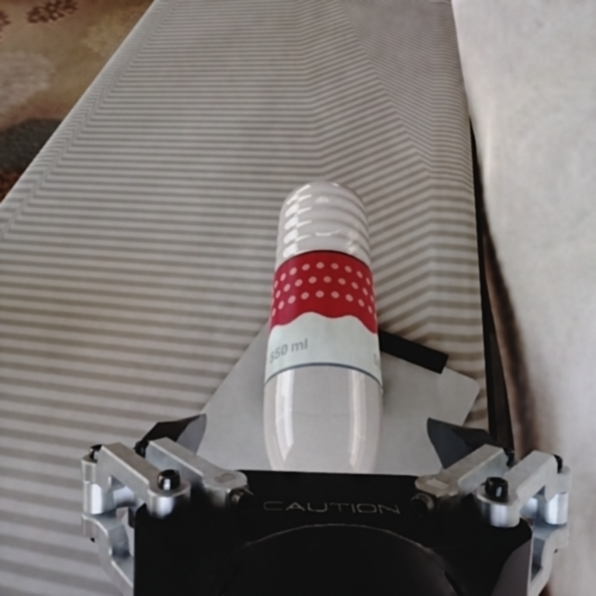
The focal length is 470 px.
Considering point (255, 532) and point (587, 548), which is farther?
point (587, 548)

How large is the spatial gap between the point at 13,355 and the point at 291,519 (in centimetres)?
30.3

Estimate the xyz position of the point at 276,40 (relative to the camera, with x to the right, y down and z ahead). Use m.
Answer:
(-0.026, -0.317, 0.586)

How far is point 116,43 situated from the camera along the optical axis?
5.460 feet

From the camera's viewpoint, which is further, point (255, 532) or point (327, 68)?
point (327, 68)

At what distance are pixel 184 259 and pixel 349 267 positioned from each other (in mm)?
158

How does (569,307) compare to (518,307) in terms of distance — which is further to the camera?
(518,307)

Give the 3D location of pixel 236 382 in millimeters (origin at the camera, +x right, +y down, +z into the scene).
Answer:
(-39, 54, 302)

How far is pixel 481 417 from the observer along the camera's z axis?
0.285m

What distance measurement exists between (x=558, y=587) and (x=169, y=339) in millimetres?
261

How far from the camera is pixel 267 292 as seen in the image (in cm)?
34.7

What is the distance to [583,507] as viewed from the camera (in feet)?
0.664

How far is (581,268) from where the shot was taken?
22.8 centimetres

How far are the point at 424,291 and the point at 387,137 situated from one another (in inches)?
7.20

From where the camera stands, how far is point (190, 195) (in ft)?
1.387

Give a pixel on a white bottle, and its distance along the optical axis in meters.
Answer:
(333,372), 0.230 meters

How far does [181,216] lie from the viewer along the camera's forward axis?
0.408m

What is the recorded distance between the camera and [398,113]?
46.5 centimetres
